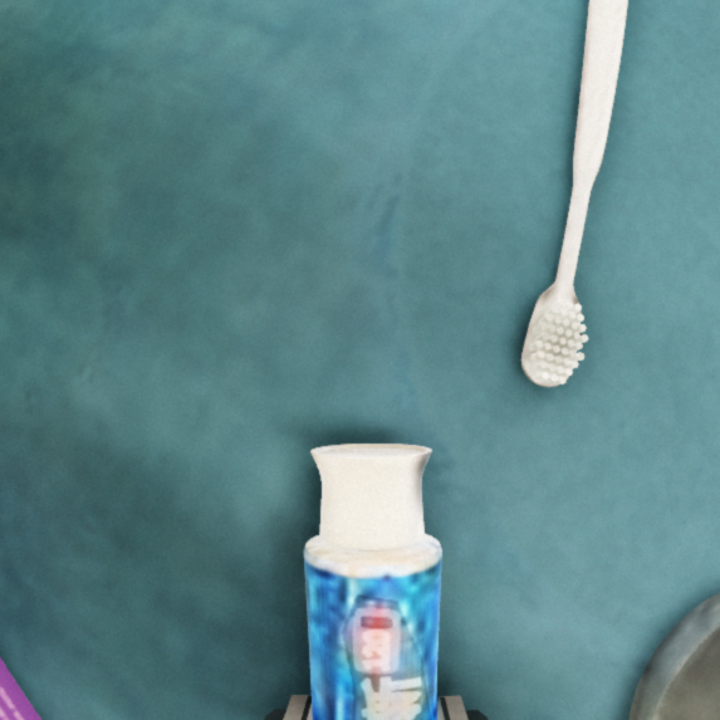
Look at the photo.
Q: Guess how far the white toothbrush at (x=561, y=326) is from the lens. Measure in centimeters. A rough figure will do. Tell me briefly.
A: Estimated at 16 cm.
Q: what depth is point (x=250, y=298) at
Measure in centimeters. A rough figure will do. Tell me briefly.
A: Looks like 18 cm.
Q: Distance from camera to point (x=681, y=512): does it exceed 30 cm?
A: no
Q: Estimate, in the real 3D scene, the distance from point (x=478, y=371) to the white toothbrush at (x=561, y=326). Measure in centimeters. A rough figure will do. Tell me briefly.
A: Looks like 3 cm.
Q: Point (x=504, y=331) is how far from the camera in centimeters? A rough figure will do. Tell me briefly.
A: Depth: 18 cm.
